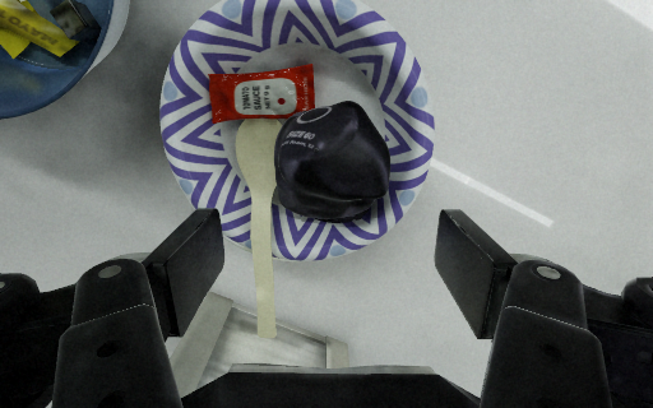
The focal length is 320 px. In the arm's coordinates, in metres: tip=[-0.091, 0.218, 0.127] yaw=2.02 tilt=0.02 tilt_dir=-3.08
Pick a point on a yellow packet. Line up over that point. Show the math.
Yellow packet: pixel (18, 45)
Spot straight below the gripper: (326, 191)
Gap right in the picture ≈ -0.208 m
Gap up in the picture ≈ 0.077 m
Picture right, in the arm's axes = (cos(yaw), sin(yaw)) = (cos(2.02), sin(2.02)) = (-0.434, 0.901)
Picture up, in the arm's axes = (-sin(yaw), cos(yaw)) = (-0.901, -0.434)
Move = gap right * picture right + gap up * picture up = -0.208 * (-0.434, 0.901) + 0.077 * (-0.901, -0.434) = (0.021, -0.221) m
New position = tip + move = (-0.091, 0.218) + (0.021, -0.221) = (-0.070, -0.003) m
Length of the move = sqrt(0.021^2 + (-0.221)^2) = 0.222 m
Lined up already (within 0.02 m)? 0.222 >= 0.02, so no
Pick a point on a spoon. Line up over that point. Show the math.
Spoon: pixel (249, 148)
Spot straight below the gripper: (326, 191)
Gap right in the picture ≈ -0.051 m
Gap up in the picture ≈ 0.012 m
Picture right, in the arm's axes = (cos(yaw), sin(yaw)) = (cos(2.02), sin(2.02)) = (-0.434, 0.901)
Picture up, in the arm's axes = (-sin(yaw), cos(yaw)) = (-0.901, -0.434)
Move = gap right * picture right + gap up * picture up = -0.051 * (-0.434, 0.901) + 0.012 * (-0.901, -0.434) = (0.011, -0.051) m
New position = tip + move = (-0.091, 0.218) + (0.011, -0.051) = (-0.080, 0.167) m
Length of the move = sqrt(0.011^2 + (-0.051)^2) = 0.052 m
Lined up already (within 0.02 m)? 0.052 >= 0.02, so no
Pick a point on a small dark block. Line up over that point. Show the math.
Small dark block: pixel (82, 29)
Spot straight below the gripper: (326, 191)
Gap right in the picture ≈ -0.156 m
Gap up in the picture ≈ 0.085 m
Picture right, in the arm's axes = (cos(yaw), sin(yaw)) = (cos(2.02), sin(2.02)) = (-0.434, 0.901)
Picture up, in the arm's axes = (-sin(yaw), cos(yaw)) = (-0.901, -0.434)
Move = gap right * picture right + gap up * picture up = -0.156 * (-0.434, 0.901) + 0.085 * (-0.901, -0.434) = (-0.009, -0.177) m
New position = tip + move = (-0.091, 0.218) + (-0.009, -0.177) = (-0.100, 0.041) m
Length of the move = sqrt((-0.009)^2 + (-0.177)^2) = 0.177 m
Lined up already (within 0.02 m)? 0.177 >= 0.02, so no
